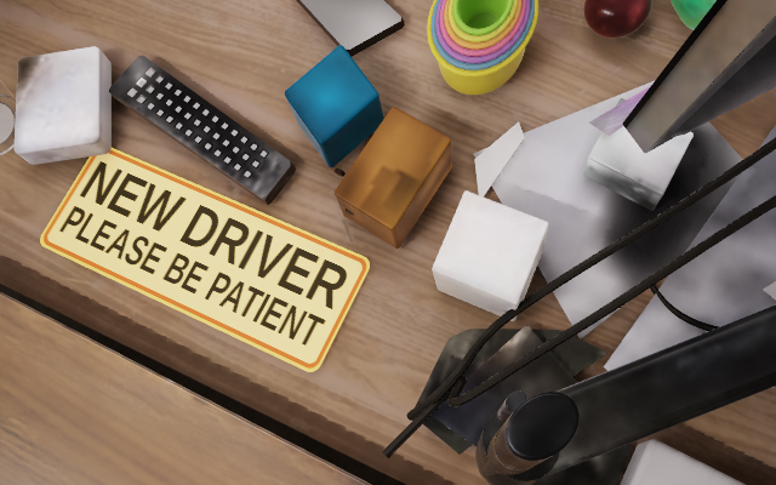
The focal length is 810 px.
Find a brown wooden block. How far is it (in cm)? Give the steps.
Location: (397, 150)
Opposite edges: (357, 224), (423, 123)
Size in the image = sqrt((423 - 357)^2 + (224 - 123)^2) = 121 px
Real size: about 9.5 cm
Distance from the camera = focal length * real size / size in the image = 810 * 9.5 / 121 = 63.6 cm
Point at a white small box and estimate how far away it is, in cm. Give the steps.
Location: (46, 114)
Opposite edges: (63, 50), (63, 159)
Size in the image = 159 - 50 = 109 px
Real size: about 9.7 cm
Distance from the camera = focal length * real size / size in the image = 810 * 9.7 / 109 = 72.1 cm
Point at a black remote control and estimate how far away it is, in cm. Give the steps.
Location: (215, 141)
Opposite edges: (188, 150), (217, 109)
Size in the image = sqrt((217 - 188)^2 + (150 - 109)^2) = 50 px
Real size: about 4.3 cm
Distance from the camera = focal length * real size / size in the image = 810 * 4.3 / 50 = 69.7 cm
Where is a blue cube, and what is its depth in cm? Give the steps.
Location: (336, 130)
Opposite edges: (309, 71), (362, 141)
Size in the image = sqrt((362 - 309)^2 + (141 - 71)^2) = 88 px
Real size: about 7.3 cm
Distance from the camera = focal length * real size / size in the image = 810 * 7.3 / 88 = 67.2 cm
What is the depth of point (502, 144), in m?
0.664
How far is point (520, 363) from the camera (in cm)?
54.2
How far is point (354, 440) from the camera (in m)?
0.610
